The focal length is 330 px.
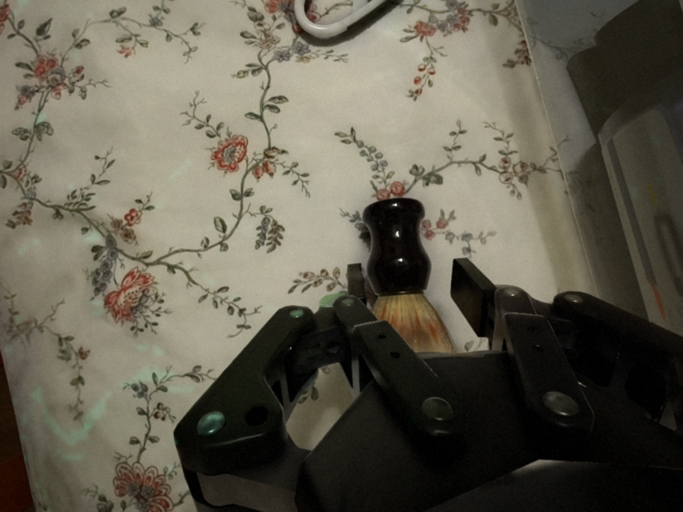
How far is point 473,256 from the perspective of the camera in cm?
21.6

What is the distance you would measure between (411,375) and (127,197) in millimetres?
208

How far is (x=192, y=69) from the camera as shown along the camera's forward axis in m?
0.224

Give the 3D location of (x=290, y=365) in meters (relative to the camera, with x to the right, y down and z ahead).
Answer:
(-0.018, 0.039, 0.119)

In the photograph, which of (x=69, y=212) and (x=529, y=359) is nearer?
(x=529, y=359)

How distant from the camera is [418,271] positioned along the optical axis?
0.582ft

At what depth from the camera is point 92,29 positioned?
0.224 metres

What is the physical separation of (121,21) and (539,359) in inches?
12.04

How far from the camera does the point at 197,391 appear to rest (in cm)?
19.8

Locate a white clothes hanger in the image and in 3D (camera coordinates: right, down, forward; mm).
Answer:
(299, 15), at (-29, -165, 229)

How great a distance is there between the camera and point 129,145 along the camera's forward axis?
0.214 meters

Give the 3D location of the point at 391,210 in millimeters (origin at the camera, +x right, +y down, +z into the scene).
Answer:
(27, -25, 182)

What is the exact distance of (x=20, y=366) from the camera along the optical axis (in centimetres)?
21.6

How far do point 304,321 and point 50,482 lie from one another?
227 mm

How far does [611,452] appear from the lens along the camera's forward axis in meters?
0.065

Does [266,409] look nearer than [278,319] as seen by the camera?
Yes

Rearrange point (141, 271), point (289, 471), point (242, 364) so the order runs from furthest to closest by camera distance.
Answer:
1. point (141, 271)
2. point (242, 364)
3. point (289, 471)

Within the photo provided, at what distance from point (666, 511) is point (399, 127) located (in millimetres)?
224
